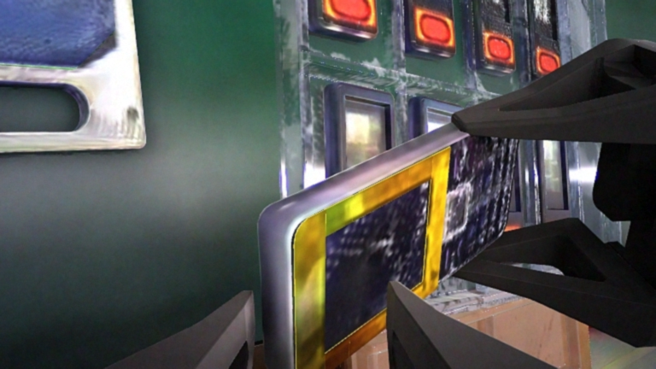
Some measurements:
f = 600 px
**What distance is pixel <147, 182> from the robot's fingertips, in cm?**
15.8 centimeters

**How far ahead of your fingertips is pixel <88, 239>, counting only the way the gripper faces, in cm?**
10.1 centimeters

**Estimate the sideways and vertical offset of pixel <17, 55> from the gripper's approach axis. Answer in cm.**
left: 12.4 centimeters; up: 4.6 centimeters

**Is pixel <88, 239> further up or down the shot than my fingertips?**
up

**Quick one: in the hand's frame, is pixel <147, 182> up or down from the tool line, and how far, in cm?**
down: 2.1 centimeters

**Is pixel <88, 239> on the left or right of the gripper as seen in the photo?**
left

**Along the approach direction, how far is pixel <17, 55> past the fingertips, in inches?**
4.2 inches

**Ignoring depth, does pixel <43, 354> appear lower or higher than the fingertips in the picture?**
lower

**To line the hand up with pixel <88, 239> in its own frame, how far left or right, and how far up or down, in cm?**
left: 10.6 centimeters; down: 3.5 centimeters

